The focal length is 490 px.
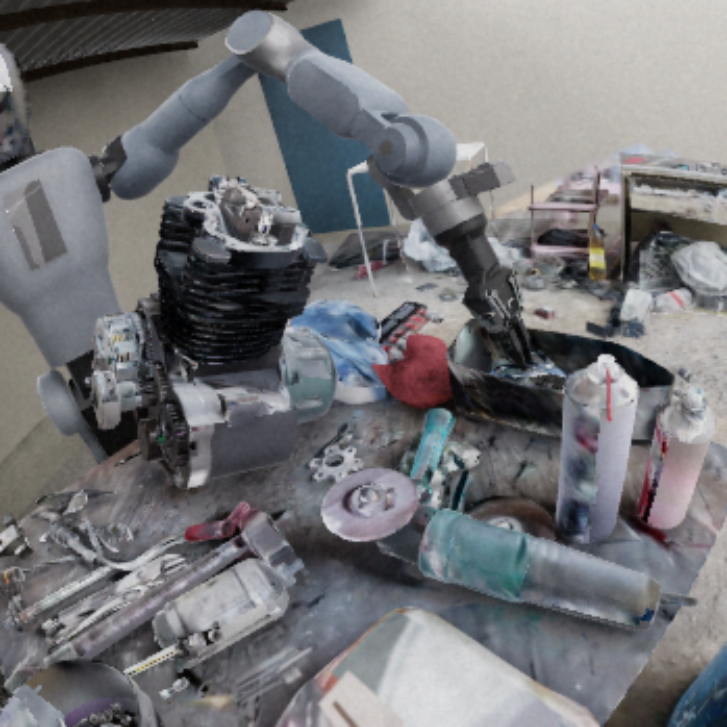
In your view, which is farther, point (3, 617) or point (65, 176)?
point (65, 176)

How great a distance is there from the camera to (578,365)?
621mm

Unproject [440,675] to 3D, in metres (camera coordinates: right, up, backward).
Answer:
(0.060, -0.232, -0.308)

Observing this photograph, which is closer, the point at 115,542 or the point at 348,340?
the point at 115,542

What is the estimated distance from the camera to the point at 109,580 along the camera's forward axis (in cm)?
51.1

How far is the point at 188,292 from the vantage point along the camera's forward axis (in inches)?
17.96

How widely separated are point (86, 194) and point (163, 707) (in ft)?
2.564

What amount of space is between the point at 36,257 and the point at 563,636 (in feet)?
2.907

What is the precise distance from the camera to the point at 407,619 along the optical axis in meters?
0.364

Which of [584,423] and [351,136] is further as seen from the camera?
[351,136]

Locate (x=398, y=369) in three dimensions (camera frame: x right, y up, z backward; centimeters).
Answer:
(5.2, -0.9, -71.6)

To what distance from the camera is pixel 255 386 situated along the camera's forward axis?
1.914 feet

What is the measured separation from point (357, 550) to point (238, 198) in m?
0.398

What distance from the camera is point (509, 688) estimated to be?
286 millimetres

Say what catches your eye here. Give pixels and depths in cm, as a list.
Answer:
- red rag (425, 386): 68.5 cm
- angle grinder (434, 536): 39.9 cm
- motorcycle engine (215, 298): 46.4 cm

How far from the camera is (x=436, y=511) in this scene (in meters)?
0.425

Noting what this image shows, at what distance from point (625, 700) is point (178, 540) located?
106.9 centimetres

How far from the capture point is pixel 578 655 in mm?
322
